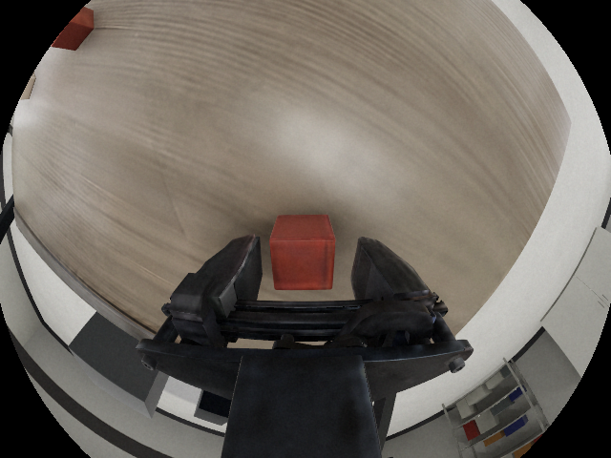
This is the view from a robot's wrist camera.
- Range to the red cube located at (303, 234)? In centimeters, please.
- 9.6 centimeters.
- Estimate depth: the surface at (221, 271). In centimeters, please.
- 7.2 centimeters.
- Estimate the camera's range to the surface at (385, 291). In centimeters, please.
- 6.1 centimeters.
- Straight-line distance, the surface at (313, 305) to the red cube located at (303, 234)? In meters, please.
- 0.036 meters.
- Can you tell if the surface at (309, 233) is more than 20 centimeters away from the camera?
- Nope.
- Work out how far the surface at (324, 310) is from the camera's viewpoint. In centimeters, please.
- 6.8 centimeters.
